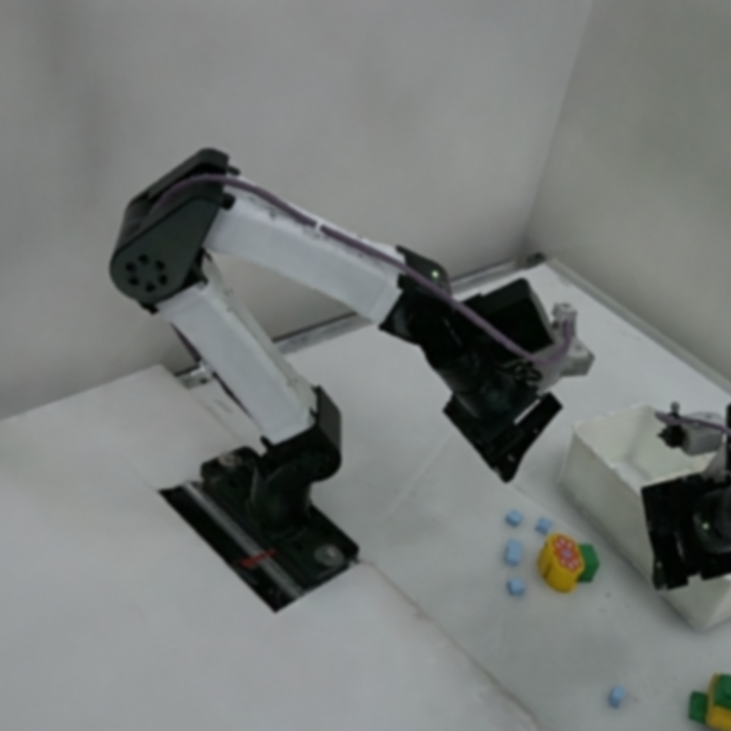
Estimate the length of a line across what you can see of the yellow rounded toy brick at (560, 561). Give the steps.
Real size ≈ 6.4 cm
Endpoints: (549, 587), (571, 538)
Size in pixels = √((571 - 549)² + (587 - 538)²) = 54 px
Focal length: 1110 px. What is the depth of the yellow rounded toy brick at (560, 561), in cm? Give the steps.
Depth = focal length · real size / size in pixels = 1110 · 6.4 / 54 = 131.6 cm
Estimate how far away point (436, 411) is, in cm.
146.0
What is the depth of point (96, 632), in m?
1.060
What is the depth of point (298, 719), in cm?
104.4
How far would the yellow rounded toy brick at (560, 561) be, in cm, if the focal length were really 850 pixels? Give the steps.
Depth = focal length · real size / size in pixels = 850 · 6.4 / 54 = 100.7 cm
